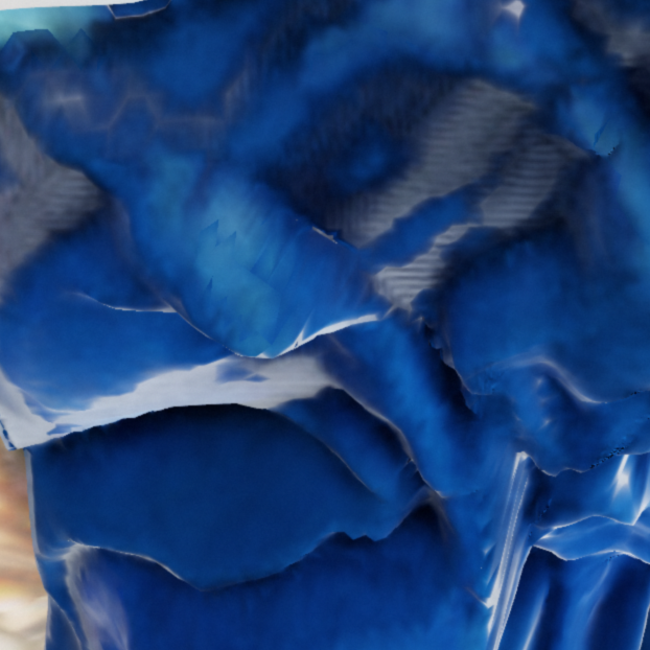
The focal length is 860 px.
The surface at <519, 599> is more remote from the camera than the surface at <187, 275> by 62 millimeters.
From the lens, the surface at <308, 526> is about 93 millimeters away.
The segment joining the surface at <308, 526> and the surface at <187, 275> has a length of 40 millimeters.
